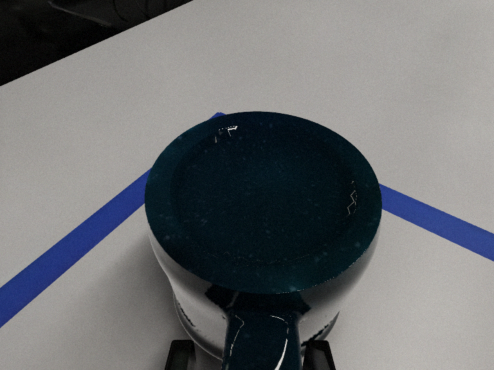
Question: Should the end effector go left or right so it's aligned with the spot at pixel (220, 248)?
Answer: left

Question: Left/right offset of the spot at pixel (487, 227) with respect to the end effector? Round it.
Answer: 0.17 m to the right

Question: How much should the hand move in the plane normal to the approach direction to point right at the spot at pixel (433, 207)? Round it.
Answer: 0.14 m to the right, 0.02 m down

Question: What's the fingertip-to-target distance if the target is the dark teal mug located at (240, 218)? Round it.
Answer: ~0.05 m

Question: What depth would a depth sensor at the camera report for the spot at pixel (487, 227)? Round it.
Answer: ~0.21 m

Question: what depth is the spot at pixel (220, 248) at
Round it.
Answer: ~0.10 m

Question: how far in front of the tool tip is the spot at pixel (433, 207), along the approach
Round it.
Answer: ~0.12 m

